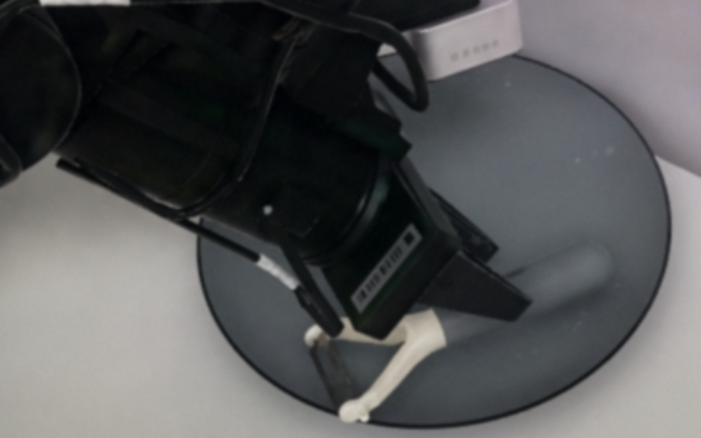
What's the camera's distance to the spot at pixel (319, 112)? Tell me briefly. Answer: About 40.0 centimetres from the camera.
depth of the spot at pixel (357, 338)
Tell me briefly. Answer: Roughly 50.6 centimetres from the viewpoint.
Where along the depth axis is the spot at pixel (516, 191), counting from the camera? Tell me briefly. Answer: Estimated at 55.4 centimetres.
